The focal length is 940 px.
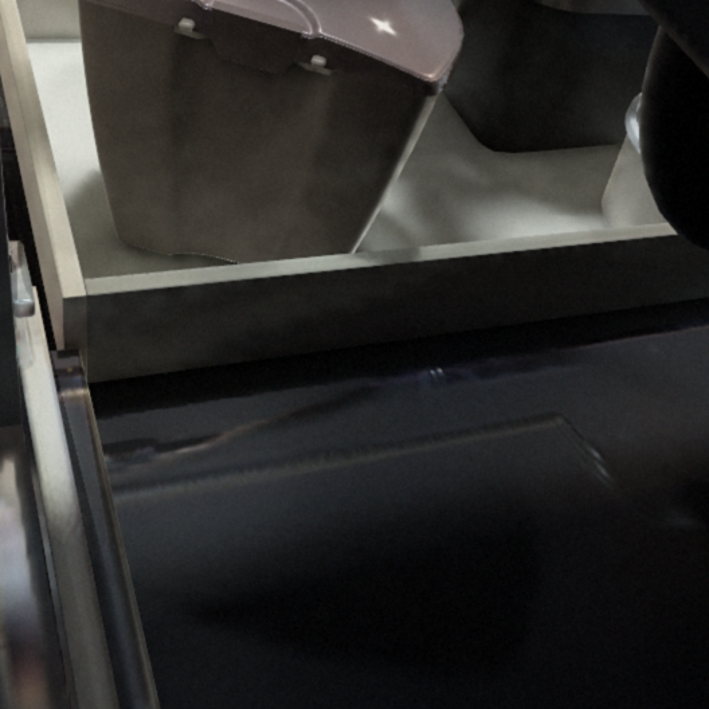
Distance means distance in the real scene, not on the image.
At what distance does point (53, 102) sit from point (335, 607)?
0.575m

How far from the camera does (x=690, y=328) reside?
0.926 m

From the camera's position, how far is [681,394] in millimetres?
863

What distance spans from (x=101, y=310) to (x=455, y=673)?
35.2 cm

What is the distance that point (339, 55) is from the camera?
0.651 meters

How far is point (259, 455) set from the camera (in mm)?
723

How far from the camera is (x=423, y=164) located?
3.241 ft

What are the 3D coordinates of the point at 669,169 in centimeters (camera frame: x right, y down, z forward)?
(13.1, -7.7, 38.7)

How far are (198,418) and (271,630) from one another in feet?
0.590

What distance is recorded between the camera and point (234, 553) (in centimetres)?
66.6

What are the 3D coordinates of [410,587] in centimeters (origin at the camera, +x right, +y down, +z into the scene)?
(4.0, 16.7, 67.7)

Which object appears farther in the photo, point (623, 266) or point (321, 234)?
point (623, 266)

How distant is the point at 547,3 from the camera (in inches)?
34.46

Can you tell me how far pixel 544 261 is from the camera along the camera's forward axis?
80.8cm

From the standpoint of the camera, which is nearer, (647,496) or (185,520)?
(185,520)

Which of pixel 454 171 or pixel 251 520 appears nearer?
pixel 251 520

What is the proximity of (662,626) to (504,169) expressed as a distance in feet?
1.687
